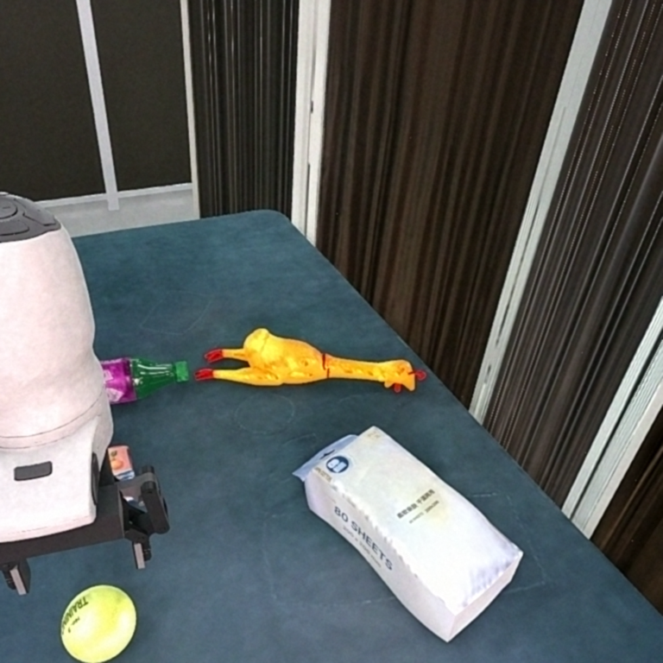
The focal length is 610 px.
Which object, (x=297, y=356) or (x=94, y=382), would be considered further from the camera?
(x=297, y=356)

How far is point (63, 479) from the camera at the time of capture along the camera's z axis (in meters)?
0.371

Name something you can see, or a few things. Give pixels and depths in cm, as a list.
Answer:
- yellow ball (86,636): 56.2 cm
- green plastic bottle (141,374): 86.5 cm
- yellow rubber chicken (278,363): 91.0 cm
- white rectangular pack (419,512): 67.4 cm

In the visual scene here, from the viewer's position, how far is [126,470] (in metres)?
0.731

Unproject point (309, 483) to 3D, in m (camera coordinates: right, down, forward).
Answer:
(-0.026, 0.181, 0.736)

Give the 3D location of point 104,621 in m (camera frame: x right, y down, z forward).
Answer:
(-0.210, 0.268, 0.569)

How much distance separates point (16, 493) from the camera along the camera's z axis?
1.186ft

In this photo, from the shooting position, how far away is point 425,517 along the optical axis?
2.199ft

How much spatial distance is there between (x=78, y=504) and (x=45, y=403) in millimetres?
63

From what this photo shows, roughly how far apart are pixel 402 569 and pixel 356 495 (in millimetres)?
92

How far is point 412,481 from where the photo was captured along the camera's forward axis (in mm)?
707

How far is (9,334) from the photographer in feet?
1.085

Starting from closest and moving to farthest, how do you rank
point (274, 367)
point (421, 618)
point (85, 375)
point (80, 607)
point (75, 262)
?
point (75, 262)
point (85, 375)
point (80, 607)
point (421, 618)
point (274, 367)

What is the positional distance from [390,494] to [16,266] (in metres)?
0.488

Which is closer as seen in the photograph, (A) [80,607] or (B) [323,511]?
(A) [80,607]

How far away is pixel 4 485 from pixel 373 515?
0.403 metres

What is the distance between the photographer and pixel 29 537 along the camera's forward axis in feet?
1.188

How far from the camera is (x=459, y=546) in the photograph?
655mm
